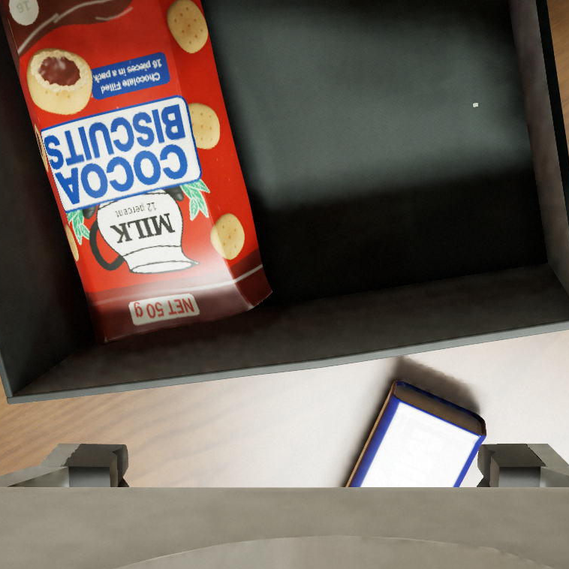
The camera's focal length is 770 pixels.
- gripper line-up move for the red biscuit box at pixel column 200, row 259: left: 35 mm, up: 38 mm
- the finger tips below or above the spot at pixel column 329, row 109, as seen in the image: below
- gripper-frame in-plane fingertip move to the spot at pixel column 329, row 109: right: 12 mm, up: 93 mm
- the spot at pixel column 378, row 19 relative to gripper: right: 30 mm, up: 126 mm, forward: 132 mm
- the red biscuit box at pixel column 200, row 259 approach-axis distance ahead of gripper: 110 mm
